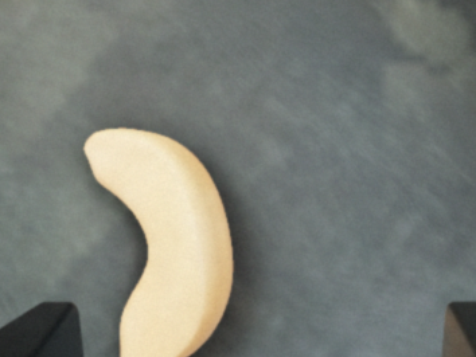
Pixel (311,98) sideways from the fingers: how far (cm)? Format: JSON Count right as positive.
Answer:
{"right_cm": 0.9}
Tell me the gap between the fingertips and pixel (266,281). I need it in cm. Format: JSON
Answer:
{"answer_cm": 9.6}
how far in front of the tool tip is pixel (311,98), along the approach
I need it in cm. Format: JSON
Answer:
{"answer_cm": 10.7}
